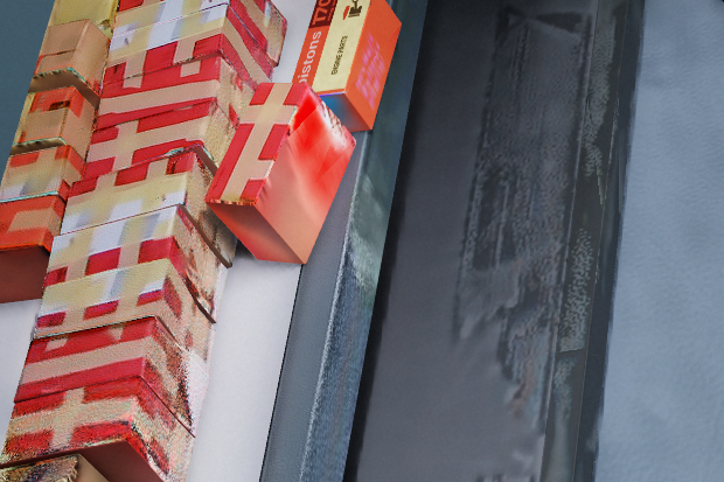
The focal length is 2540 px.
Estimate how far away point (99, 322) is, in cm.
211.5
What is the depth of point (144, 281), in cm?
211.4
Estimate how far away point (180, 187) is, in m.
2.16
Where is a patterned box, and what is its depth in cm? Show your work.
Position in the image: (136, 295)
Opposite edges: (44, 288), (208, 321)
Apparent size = √((208 - 44)² + (321 - 288)²) = 167 px
Physical size ≈ 14.4 cm
Depth = focal length · physical size / apparent size = 2540 · 14.4 / 167 = 219.0 cm
